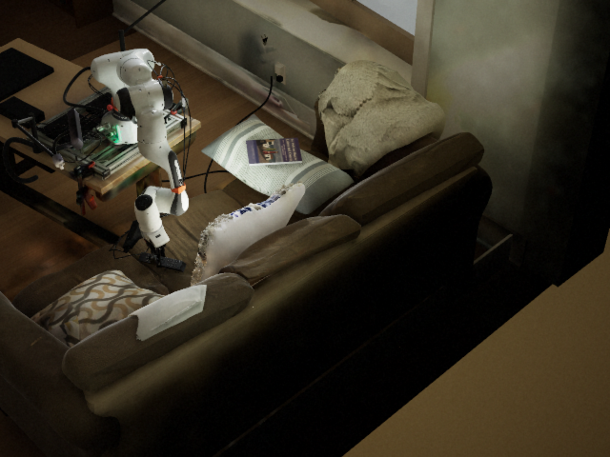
The length of the book seen at 276,156 is about 0.8 feet.
